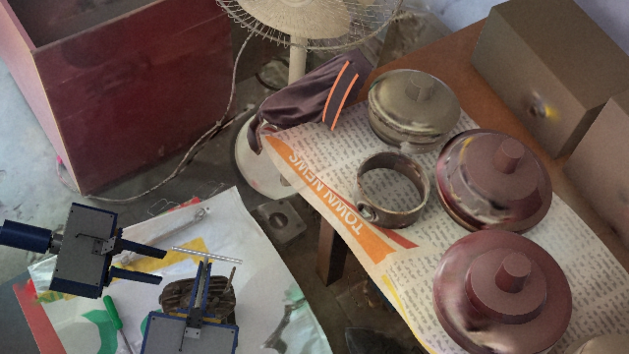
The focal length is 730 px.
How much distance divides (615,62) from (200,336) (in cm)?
86.7

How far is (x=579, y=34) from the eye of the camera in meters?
1.32

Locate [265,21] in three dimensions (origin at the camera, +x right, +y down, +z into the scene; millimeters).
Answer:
(-115, -370, 1729)

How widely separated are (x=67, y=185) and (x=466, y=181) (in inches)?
54.37

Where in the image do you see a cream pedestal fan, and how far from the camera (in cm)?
[295, 13], 169.1 cm

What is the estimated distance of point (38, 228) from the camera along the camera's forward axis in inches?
49.34

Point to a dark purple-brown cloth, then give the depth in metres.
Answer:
(288, 105), 1.358 metres

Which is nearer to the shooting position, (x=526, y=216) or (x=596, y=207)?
(x=526, y=216)

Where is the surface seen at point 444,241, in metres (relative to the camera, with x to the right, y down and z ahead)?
(0.220, 0.109, 1.230)

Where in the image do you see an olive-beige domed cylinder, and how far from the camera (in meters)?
(393, 117), 1.263 meters

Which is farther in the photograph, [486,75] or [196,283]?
[486,75]

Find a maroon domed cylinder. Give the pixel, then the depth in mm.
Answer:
[477, 195], 1190 mm

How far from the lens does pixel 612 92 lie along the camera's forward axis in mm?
1250

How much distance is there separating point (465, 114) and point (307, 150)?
1.053 feet

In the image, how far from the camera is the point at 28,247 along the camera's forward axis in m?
1.24

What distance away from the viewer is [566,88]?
124.5cm

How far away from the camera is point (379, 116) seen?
1.27 metres

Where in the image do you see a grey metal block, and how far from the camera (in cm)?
[276, 211], 189.4 cm

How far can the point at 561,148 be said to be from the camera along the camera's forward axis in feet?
4.31

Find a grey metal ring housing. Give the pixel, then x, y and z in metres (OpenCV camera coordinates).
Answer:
(418, 179), at (0.181, 0.004, 1.269)

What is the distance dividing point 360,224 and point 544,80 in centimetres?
41.4

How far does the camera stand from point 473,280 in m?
1.08
